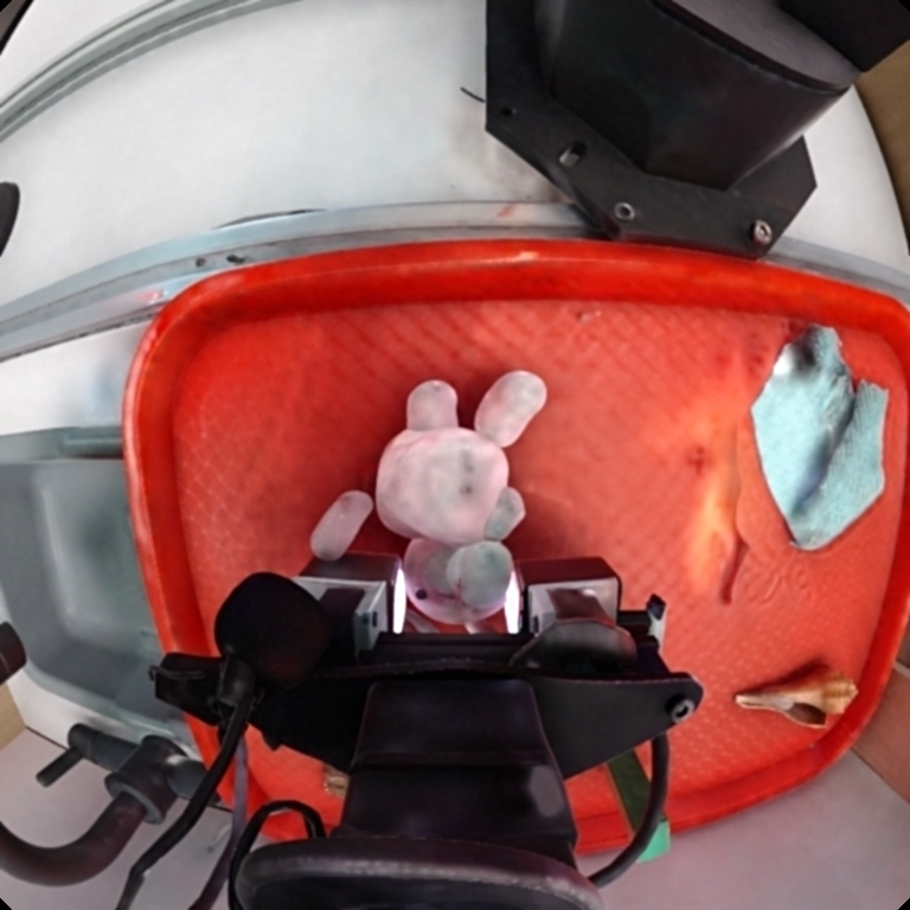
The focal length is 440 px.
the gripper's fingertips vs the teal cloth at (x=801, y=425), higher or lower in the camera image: lower
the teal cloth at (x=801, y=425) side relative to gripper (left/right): right
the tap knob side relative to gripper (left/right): left
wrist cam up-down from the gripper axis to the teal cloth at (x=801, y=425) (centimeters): 5.4 up
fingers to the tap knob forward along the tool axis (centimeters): 0.8
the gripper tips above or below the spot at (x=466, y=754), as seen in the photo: above
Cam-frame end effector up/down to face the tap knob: down
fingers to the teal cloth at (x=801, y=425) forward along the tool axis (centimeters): 1.8
